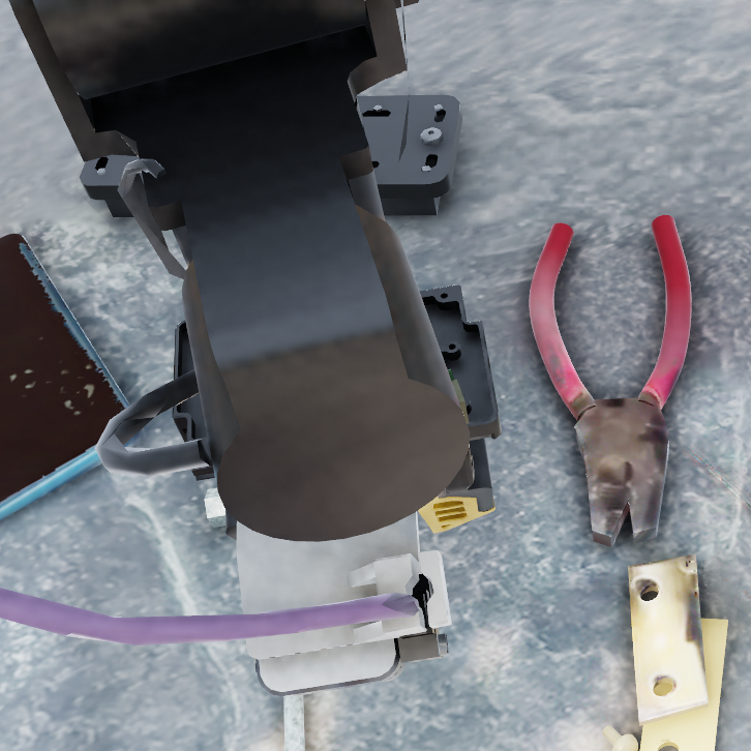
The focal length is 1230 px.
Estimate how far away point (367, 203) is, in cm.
32.5
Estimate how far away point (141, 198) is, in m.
0.30
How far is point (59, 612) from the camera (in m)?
0.27
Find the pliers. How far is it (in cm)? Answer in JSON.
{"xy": [632, 473], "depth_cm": 52.3}
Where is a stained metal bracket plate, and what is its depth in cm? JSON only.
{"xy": [656, 637], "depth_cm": 47.7}
